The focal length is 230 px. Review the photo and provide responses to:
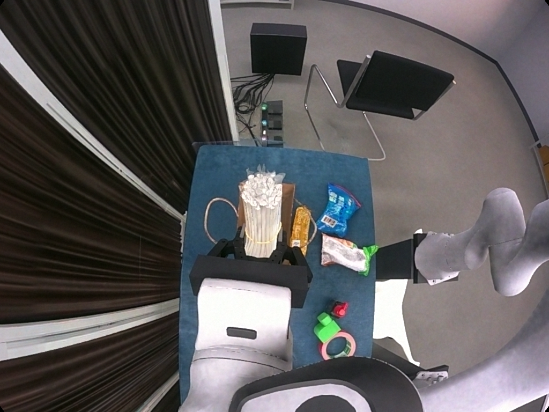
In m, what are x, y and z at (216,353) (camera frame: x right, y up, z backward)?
(-0.043, -0.109, -0.146)

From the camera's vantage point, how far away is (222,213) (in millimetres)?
709

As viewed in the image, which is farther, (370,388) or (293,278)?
(293,278)

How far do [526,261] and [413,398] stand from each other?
462 mm

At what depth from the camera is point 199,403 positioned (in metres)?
0.11

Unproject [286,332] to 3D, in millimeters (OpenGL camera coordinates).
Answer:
(8, -89, -147)

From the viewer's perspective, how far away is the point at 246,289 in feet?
0.48

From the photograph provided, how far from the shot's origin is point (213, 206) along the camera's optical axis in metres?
0.71

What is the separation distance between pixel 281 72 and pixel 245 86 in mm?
347

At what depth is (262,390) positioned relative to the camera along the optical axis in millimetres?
98

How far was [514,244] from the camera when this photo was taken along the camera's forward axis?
300 millimetres

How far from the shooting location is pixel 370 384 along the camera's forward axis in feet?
0.27

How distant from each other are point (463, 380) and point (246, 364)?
19.0 cm

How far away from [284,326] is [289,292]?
24mm

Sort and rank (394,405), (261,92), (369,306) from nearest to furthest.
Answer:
(394,405)
(369,306)
(261,92)

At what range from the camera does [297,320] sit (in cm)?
62.4

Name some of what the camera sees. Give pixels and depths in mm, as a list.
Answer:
- green toy block (319,330): 566 mm
- blue snack bag (344,206): 677 mm

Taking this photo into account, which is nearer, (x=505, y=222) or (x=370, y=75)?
(x=505, y=222)
